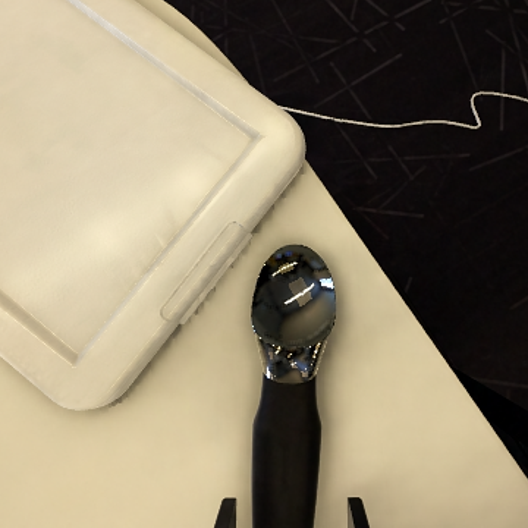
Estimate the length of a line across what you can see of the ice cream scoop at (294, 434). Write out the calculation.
Real size: about 3.4 cm
Opposite edges: (252, 434), (321, 434)
Size in the image = 321 - 252 = 69 px
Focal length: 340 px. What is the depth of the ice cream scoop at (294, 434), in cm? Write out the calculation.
Depth = focal length * real size / size in the image = 340 * 3.4 / 69 = 16.8 cm
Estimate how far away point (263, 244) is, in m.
0.20
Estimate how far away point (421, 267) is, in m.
0.95
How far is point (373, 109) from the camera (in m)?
1.00
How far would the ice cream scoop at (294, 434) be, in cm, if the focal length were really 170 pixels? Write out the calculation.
Depth = focal length * real size / size in the image = 170 * 3.4 / 69 = 8.4 cm
